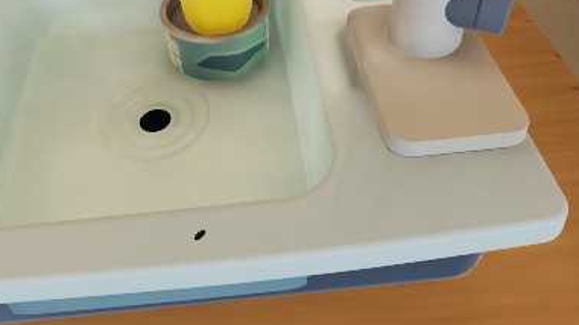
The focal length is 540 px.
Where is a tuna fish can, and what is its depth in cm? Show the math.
Pixel: (230, 55)
Edges: (172, 58), (268, 46)
Size in the image = sqrt((268 - 172)**2 + (58 - 46)**2) = 97 px
True size ~ 5.9 cm
Distance = focal length * true size / size in the image = 540 * 5.9 / 97 = 32.8 cm
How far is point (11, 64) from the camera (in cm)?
30.5
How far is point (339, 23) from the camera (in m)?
0.254
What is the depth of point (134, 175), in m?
0.276
